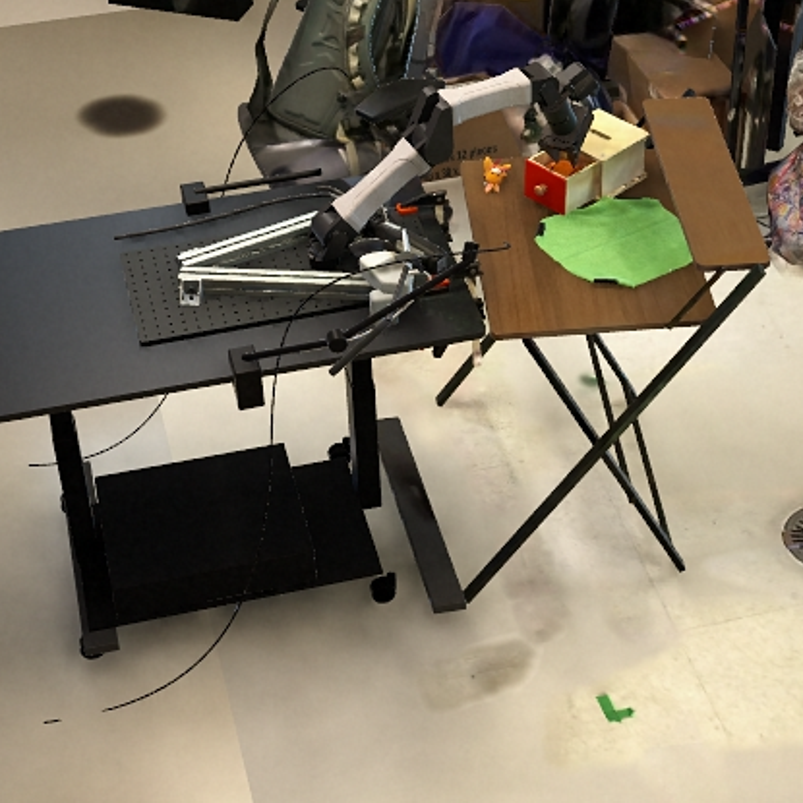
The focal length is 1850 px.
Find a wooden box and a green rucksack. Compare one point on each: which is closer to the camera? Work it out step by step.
Wooden box: at (610, 146), depth ≈ 390.8 cm
Green rucksack: at (345, 8), depth ≈ 449.2 cm
Compare the depths: 390.8 < 449.2
Closer: wooden box
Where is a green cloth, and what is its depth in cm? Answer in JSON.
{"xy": [633, 233], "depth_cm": 383.8}
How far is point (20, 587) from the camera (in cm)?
404.0
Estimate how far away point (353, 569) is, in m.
3.927
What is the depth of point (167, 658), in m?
3.868
